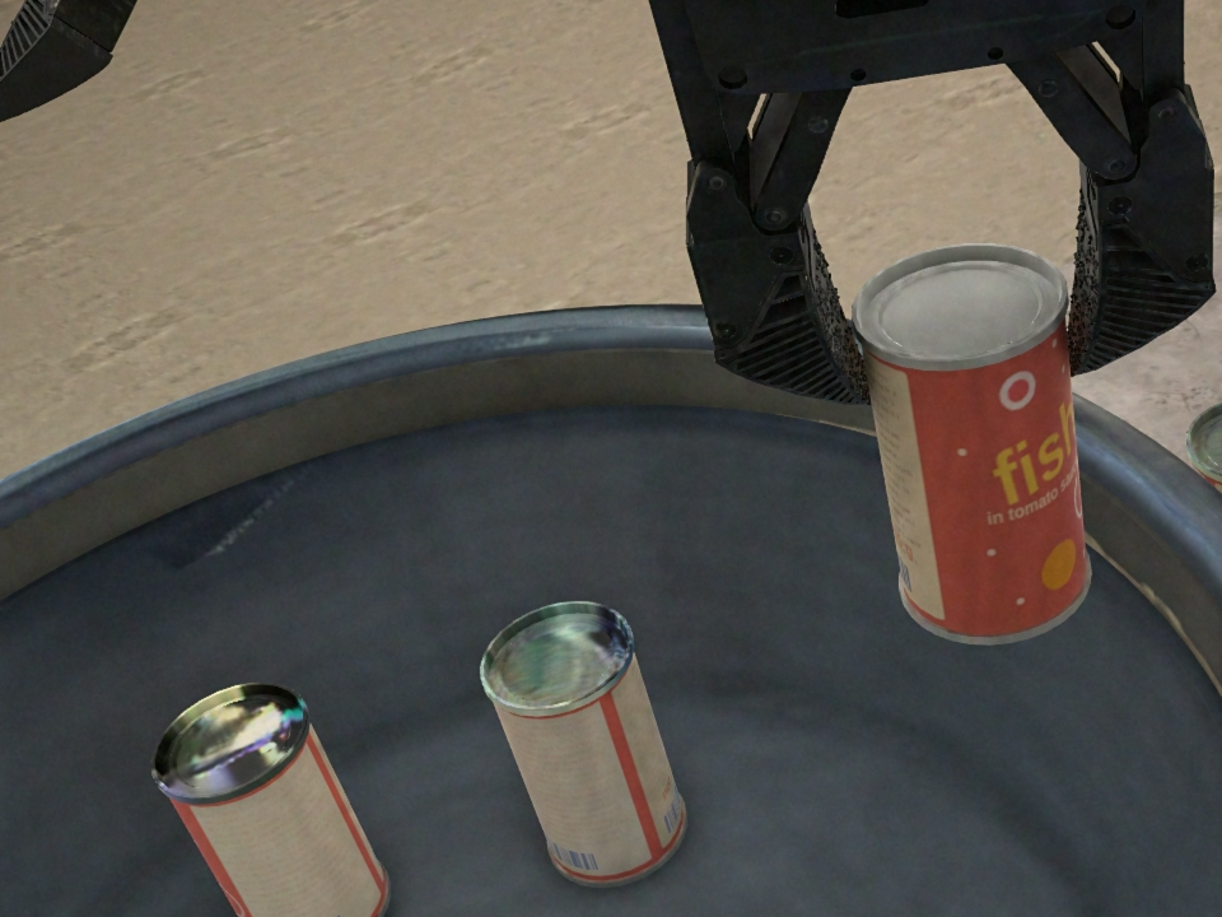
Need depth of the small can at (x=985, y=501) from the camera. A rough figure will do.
16 inches or so.

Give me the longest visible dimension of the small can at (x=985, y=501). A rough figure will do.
4 inches or so.

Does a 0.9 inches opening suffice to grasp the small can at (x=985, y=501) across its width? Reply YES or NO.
NO

